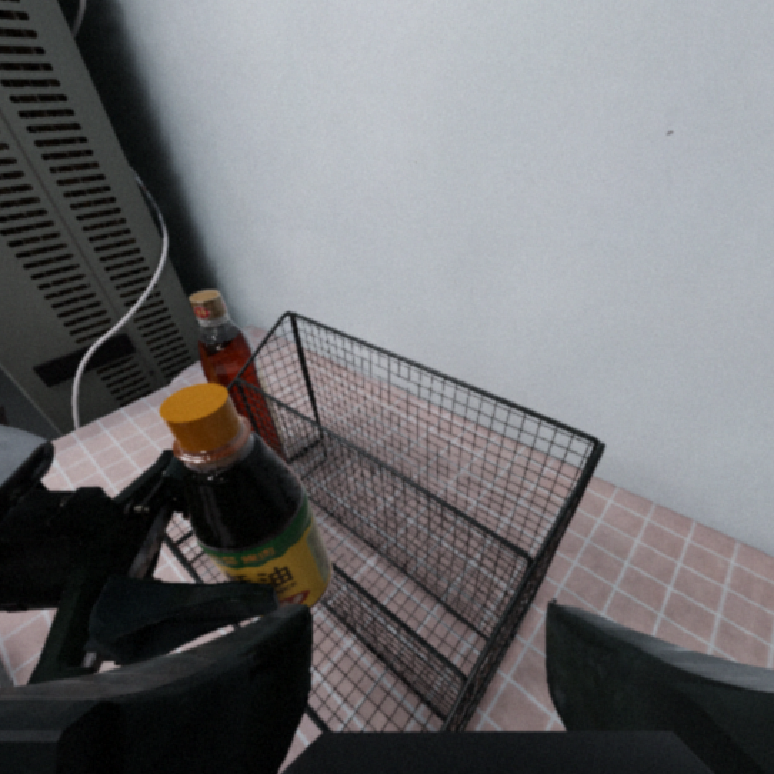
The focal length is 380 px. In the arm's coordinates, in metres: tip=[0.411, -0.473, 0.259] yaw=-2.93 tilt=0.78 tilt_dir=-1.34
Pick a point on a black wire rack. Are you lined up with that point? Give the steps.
Black wire rack: pixel (466, 690)
Spot straight below the gripper: (428, 756)
Gap right in the image ≈ 0.024 m
Gap up in the image ≈ 0.028 m
Image right, in the arm's axes = (cos(yaw), sin(yaw)) = (cos(-2.93), sin(-2.93)) = (-0.978, -0.210)
Image up, in the arm's axes = (-sin(yaw), cos(yaw)) = (0.210, -0.978)
Move = gap right × image right + gap up × image up = 0.024 × (-0.978, -0.210) + 0.028 × (0.210, -0.978) = (-0.018, -0.032) m
Goal = tip + move = (0.411, -0.473) + (-0.018, -0.032) = (0.393, -0.505) m
Distance to move = √((-0.018)² + (-0.032)²) = 0.037 m
Lined up (within 0.02 m)? 0.037 ≥ 0.02, so no
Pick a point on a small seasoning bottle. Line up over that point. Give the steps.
Small seasoning bottle: pixel (233, 494)
Spot straight below the gripper: (428, 756)
Gap right in the image ≈ -0.081 m
Gap up in the image ≈ 0.065 m
Image right, in the arm's axes = (cos(yaw), sin(yaw)) = (cos(-2.93), sin(-2.93)) = (-0.978, -0.210)
Image up, in the arm's axes = (-sin(yaw), cos(yaw)) = (0.210, -0.978)
Move = gap right × image right + gap up × image up = -0.081 × (-0.978, -0.210) + 0.065 × (0.210, -0.978) = (0.093, -0.047) m
Goal = tip + move = (0.411, -0.473) + (0.093, -0.047) = (0.504, -0.520) m
Distance to move = √(0.093² + (-0.047)²) = 0.104 m
Lined up already (within 0.02 m)? 0.104 ≥ 0.02, so no
